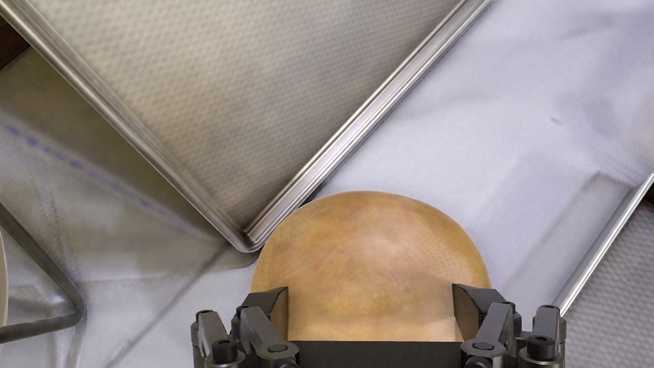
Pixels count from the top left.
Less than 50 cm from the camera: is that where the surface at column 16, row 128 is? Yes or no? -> Yes.
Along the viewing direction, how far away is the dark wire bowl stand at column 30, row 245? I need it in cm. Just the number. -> 24.9
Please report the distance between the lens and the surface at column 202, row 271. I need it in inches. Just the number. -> 11.4
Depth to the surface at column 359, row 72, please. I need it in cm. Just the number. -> 29.4
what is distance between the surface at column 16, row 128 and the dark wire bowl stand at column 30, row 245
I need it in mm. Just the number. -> 120
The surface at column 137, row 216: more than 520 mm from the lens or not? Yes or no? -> No.
